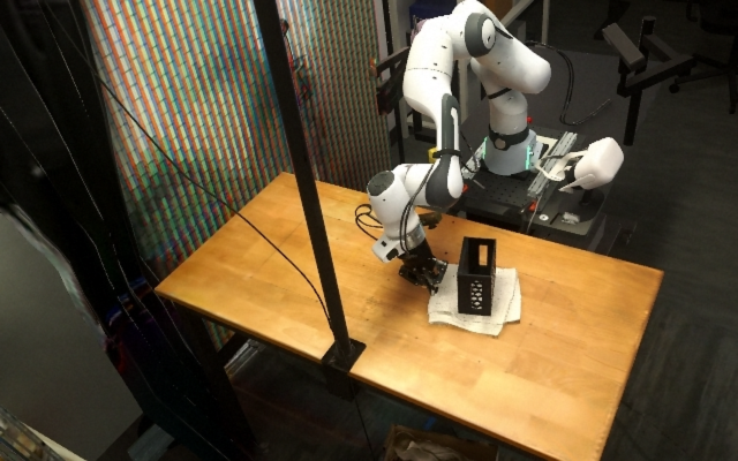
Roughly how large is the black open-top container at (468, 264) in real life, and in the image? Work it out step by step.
Real size ~ 18.6 cm
Edge pixels: (473, 314), (479, 237)
Size in the image = sqrt((479 - 473)**2 + (314 - 237)**2) = 77 px
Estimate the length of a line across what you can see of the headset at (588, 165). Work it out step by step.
Real size ~ 20.9 cm
Edge pixels: (550, 178), (623, 155)
Size in the image = sqrt((623 - 550)**2 + (178 - 155)**2) = 77 px
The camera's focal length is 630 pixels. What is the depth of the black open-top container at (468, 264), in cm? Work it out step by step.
Depth = focal length * real size / size in the image = 630 * 18.6 / 77 = 152.2 cm
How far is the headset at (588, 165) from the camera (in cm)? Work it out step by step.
Depth = focal length * real size / size in the image = 630 * 20.9 / 77 = 171.0 cm
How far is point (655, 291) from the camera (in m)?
1.516
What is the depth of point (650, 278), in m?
1.549
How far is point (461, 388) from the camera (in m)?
1.373
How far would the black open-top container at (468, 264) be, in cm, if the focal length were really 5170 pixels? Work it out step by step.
Depth = focal length * real size / size in the image = 5170 * 18.6 / 77 = 1248.9 cm
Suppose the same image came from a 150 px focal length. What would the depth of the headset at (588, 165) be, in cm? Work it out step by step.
Depth = focal length * real size / size in the image = 150 * 20.9 / 77 = 40.7 cm
